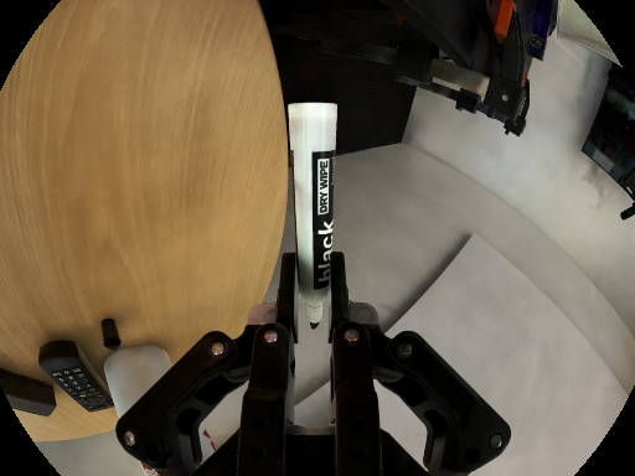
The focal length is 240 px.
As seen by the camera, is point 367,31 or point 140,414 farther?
point 367,31

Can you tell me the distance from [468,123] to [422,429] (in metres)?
1.521

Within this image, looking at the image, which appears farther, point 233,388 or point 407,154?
point 407,154

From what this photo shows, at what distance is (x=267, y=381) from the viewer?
0.206ft

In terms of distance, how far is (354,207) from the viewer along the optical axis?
0.904 meters

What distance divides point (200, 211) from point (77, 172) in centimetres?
9.8

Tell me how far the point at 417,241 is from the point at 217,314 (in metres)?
0.723

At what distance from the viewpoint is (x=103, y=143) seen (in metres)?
0.091

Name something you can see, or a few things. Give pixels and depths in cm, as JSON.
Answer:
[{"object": "white marker", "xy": [313, 164], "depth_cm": 8.4}, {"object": "black marker cap", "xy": [109, 339], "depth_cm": 13.9}, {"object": "black remote control", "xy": [97, 397], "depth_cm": 15.2}]

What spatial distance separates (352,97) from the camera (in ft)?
3.434

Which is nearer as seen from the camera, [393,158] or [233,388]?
[233,388]

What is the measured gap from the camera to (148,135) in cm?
10.9

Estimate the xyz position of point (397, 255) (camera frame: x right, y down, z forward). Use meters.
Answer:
(0.255, 0.057, 0.740)

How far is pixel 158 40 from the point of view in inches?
3.01

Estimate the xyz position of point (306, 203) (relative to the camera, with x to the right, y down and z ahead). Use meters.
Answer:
(-0.004, -0.013, 0.092)

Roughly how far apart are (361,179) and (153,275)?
1.022 m

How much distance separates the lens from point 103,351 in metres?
0.164

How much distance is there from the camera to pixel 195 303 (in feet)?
0.742
